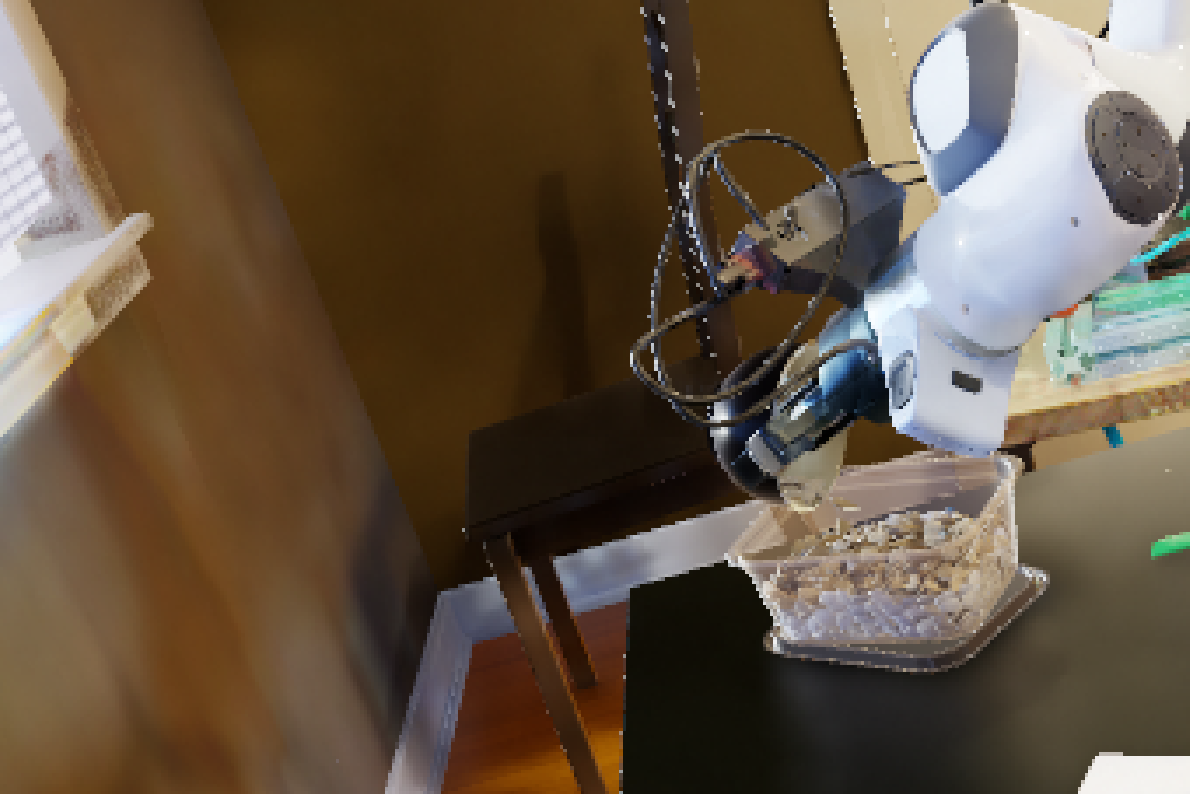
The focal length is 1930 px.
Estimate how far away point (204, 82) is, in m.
2.869
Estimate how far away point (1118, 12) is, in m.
1.120
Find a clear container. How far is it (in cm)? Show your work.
Position in the image: (834, 589)
Opposite edges: (731, 563), (1014, 543)
Size in the image = sqrt((1014 - 731)^2 + (563 - 543)^2) = 284 px
Real size: about 18.4 cm
Depth = focal length * real size / size in the image = 1930 * 18.4 / 284 = 125.0 cm
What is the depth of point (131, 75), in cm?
255.2
